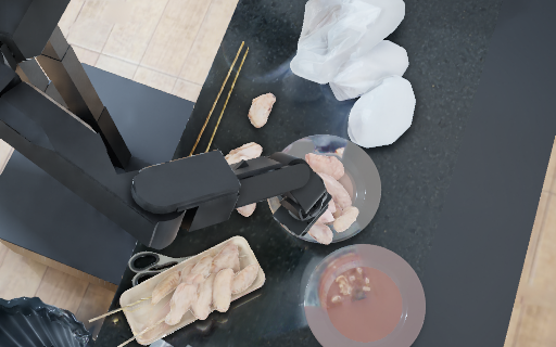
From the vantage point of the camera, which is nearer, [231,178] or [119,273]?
[231,178]

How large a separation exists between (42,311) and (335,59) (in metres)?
0.976

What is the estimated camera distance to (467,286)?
153.8 cm

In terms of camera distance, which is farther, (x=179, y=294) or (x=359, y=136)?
(x=359, y=136)

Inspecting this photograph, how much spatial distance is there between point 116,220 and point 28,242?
3.841 ft

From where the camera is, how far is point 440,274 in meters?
1.548

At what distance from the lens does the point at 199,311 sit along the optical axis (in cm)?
149.4

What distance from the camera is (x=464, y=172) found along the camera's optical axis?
162.0 centimetres

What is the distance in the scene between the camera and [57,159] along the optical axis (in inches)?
46.69

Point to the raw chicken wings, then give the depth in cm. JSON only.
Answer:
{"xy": [184, 294], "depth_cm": 149.4}

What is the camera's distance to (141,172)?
1174mm

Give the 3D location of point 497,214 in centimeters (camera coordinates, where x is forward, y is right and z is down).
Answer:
(158.8, 44.9, 8.3)

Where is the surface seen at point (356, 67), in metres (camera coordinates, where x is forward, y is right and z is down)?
(1.643, 0.166, -0.224)

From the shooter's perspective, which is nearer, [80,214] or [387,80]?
[387,80]

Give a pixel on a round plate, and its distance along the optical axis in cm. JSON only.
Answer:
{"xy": [354, 159], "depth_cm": 160.8}

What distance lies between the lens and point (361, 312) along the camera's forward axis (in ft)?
4.965

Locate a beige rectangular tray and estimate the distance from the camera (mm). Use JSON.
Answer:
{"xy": [124, 299], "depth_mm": 1525}

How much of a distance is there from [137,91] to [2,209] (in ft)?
1.758

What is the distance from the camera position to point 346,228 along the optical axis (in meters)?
1.549

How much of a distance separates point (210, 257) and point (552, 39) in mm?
893

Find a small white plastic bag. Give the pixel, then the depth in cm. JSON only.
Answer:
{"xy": [374, 125], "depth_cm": 161.4}

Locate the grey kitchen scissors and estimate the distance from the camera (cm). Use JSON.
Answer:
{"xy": [162, 260], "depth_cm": 156.3}
